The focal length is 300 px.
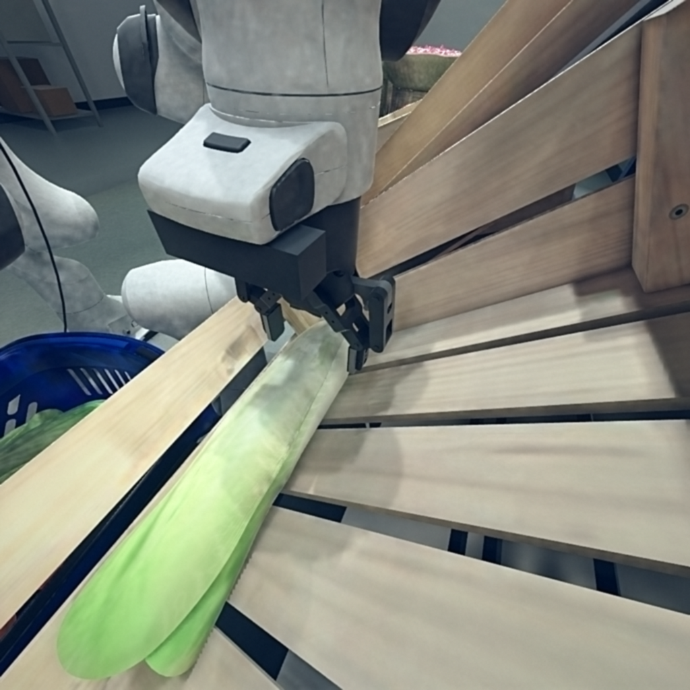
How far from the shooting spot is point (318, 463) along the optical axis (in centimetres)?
24.9

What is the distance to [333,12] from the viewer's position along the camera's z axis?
11.2 cm

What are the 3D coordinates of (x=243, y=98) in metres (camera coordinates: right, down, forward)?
(-0.043, -0.105, 0.126)

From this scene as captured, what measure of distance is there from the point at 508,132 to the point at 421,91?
1.385 metres

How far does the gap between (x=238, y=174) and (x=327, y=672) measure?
0.713 ft

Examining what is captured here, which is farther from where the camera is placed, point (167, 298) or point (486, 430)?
point (167, 298)

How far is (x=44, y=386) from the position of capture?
0.411 metres

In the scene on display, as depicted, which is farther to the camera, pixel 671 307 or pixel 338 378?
pixel 338 378

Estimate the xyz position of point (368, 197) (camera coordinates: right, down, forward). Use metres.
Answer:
(0.028, -0.175, 0.353)

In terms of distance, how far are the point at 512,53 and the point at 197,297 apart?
426mm

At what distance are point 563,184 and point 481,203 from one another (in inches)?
2.07

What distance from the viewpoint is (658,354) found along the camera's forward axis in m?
0.159

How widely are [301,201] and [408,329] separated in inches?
9.18

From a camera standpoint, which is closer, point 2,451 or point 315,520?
point 315,520

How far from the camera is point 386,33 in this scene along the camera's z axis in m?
0.194

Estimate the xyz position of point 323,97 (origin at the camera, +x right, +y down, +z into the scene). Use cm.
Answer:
(-0.9, -10.5, 12.6)

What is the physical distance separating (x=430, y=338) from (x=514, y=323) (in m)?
0.079

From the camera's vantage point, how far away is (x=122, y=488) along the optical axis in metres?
0.222

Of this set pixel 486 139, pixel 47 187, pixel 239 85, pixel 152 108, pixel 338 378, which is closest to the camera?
pixel 239 85

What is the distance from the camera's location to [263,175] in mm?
116

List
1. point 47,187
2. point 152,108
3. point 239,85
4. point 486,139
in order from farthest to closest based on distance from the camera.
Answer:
point 47,187 → point 152,108 → point 486,139 → point 239,85

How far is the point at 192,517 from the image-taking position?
0.624 feet

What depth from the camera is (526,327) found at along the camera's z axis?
0.234 meters
